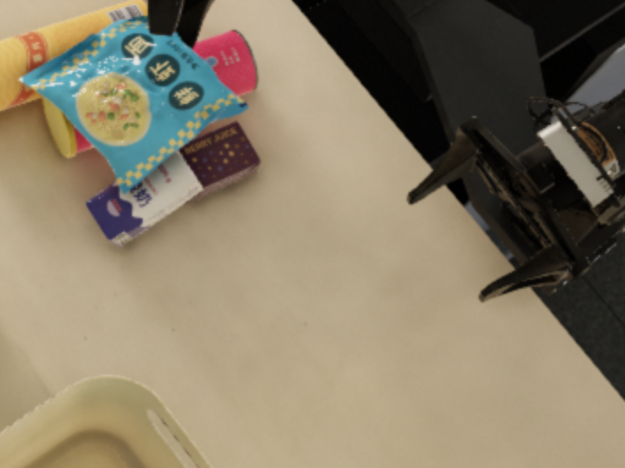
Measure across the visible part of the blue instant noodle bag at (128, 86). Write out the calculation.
Physical size ≈ 14.5 cm
Endpoints: (85, 38), (182, 146)
Size in the image = sqrt((182 - 85)^2 + (146 - 38)^2) = 145 px
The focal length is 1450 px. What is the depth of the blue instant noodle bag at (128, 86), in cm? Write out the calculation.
Depth = focal length * physical size / size in the image = 1450 * 14.5 / 145 = 145.0 cm
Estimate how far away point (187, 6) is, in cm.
141.6
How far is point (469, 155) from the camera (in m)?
1.24
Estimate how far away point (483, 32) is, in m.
1.55
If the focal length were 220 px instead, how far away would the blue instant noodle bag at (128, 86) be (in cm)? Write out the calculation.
Depth = focal length * physical size / size in the image = 220 * 14.5 / 145 = 22.0 cm
